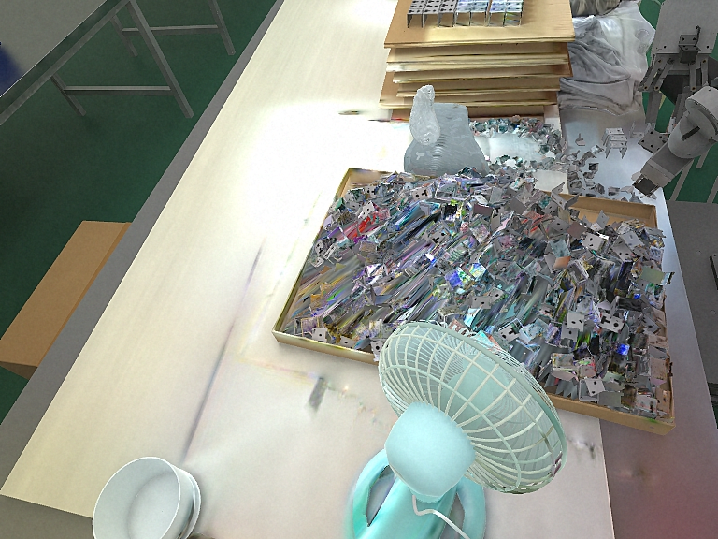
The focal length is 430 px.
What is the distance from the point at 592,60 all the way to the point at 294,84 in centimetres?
80.2

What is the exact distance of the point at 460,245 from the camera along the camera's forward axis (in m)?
0.711

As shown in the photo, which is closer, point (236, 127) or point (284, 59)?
point (236, 127)

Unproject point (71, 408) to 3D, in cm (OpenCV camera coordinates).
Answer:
(-51.7, 25.0, 77.9)

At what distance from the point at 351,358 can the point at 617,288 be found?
44.7cm

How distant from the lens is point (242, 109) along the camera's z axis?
1.254m

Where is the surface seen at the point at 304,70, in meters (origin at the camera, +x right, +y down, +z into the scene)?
(-0.168, -0.609, 1.328)

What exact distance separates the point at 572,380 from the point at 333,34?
129.5 centimetres

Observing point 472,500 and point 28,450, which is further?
point 28,450

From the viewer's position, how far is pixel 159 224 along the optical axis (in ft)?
3.360

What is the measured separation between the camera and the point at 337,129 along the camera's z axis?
3.734 feet

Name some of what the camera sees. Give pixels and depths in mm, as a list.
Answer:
- shallow rectangular tray (316,344): 751 mm
- mint green fan (463,433): 421 mm

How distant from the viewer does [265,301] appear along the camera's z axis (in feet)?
2.805

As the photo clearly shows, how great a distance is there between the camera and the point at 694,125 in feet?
1.595

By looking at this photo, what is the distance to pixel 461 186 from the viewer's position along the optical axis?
814mm

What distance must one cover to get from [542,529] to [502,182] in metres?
0.569

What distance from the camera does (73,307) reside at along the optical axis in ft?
4.465
